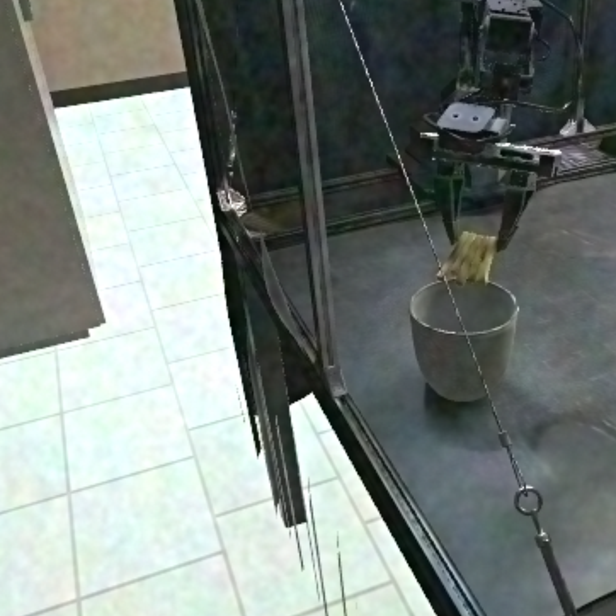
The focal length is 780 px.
Q: how far is pixel column 262, row 205 from pixel column 451, row 356 in real life
A: 0.69 m
Q: Report the depth value at pixel column 63, row 240.
A: 2.41 m
Q: Estimate the distance that separates pixel column 404, row 102 and pixel column 63, row 240.
A: 1.25 m
Q: Check whether the distance from the camera to pixel column 502, row 541 exceeds 1 m.
A: no
Q: Measure how far pixel column 422, row 147 and pixel column 502, row 541 are from each other.
A: 0.43 m
Q: How far is pixel column 451, row 356 from where the picture was taken?
A: 0.85 m
